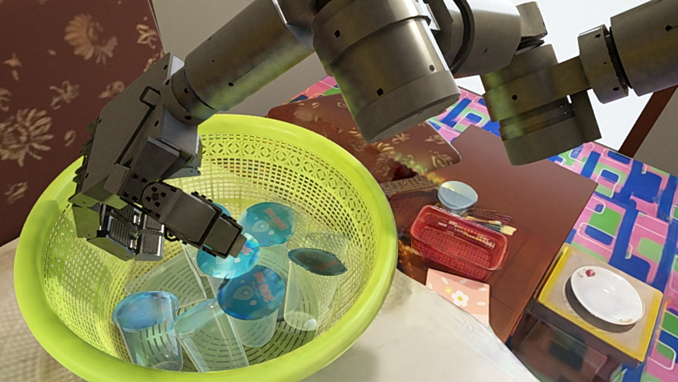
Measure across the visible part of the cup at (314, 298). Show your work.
Physical size ≈ 9.2 cm
Edges: (313, 330), (318, 249)
Size in the image = √((318 - 313)² + (330 - 249)²) = 81 px
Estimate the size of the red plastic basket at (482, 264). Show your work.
Physical size ≈ 22.9 cm
Edges: (412, 225), (501, 262)
Size in the image = √((501 - 412)² + (262 - 225)²) = 96 px
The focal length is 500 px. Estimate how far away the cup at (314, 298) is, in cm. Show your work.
Depth = focal length × physical size / size in the image = 500 × 9.2 / 81 = 56.8 cm
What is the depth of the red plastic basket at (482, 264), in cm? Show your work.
Depth = focal length × physical size / size in the image = 500 × 22.9 / 96 = 119.3 cm
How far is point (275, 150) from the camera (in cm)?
63.0
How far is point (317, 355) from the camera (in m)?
0.400
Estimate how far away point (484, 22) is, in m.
0.370
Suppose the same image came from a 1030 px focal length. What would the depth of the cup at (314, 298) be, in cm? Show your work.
Depth = focal length × physical size / size in the image = 1030 × 9.2 / 81 = 117.0 cm
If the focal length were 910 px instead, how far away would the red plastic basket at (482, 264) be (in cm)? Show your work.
Depth = focal length × physical size / size in the image = 910 × 22.9 / 96 = 217.1 cm
